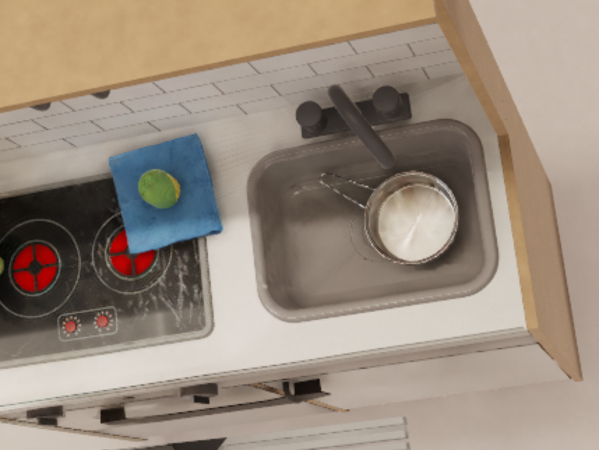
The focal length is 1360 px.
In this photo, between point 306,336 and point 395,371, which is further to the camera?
point 395,371

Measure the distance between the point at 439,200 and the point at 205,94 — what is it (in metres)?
0.265

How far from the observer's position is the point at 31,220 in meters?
1.472

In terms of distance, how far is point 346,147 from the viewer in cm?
138.9

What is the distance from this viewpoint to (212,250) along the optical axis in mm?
1411

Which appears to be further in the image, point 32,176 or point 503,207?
point 32,176

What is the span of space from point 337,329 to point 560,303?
0.397 m

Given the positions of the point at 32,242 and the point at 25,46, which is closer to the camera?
the point at 25,46

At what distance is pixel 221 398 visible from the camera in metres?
1.580

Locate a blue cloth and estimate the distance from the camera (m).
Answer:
(191, 160), 1.427 m

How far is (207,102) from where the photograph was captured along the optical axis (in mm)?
1382

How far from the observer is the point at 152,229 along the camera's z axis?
1.424 meters

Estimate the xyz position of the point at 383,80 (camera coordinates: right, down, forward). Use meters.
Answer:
(0.085, -0.146, 1.373)

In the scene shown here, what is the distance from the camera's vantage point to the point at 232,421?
72.16 inches

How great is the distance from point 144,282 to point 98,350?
0.085 meters

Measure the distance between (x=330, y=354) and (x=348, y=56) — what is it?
295 mm

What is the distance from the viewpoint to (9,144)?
56.91 inches

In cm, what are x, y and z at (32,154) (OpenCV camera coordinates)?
(-29.3, -7.7, 148.7)

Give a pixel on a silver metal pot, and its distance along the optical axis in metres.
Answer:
(419, 228), 1.409 metres
